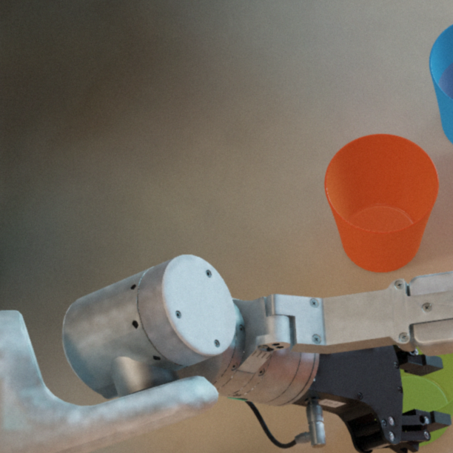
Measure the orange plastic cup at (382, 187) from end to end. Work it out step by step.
Actual size ≈ 9.7 cm
Opposite edges: (365, 135), (407, 263)
Apparent size = √((407 - 365)² + (263 - 135)²) = 135 px
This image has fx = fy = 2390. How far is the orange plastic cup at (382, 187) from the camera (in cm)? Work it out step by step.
Depth = focal length · actual size / apparent size = 2390 · 9.7 / 135 = 171.7 cm
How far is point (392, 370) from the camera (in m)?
1.492
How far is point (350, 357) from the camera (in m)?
1.460
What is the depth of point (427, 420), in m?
1.512
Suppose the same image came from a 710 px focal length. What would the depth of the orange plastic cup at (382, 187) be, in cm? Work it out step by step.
Depth = focal length · actual size / apparent size = 710 · 9.7 / 135 = 51.0 cm
